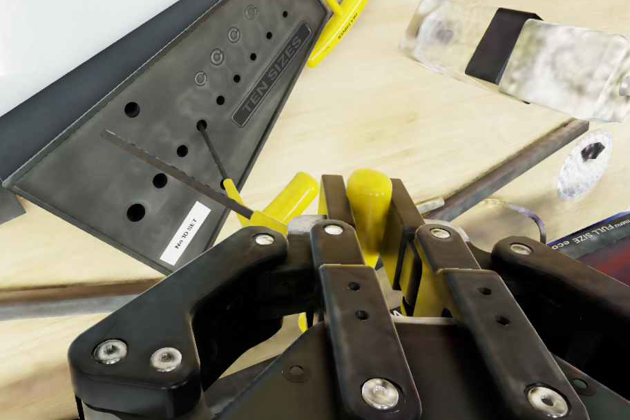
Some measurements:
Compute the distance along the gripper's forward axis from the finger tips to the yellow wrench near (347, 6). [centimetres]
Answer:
19.4 centimetres.
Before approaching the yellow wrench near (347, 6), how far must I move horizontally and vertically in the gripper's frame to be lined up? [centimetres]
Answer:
1.6 centimetres to the right, then 4.7 centimetres up.
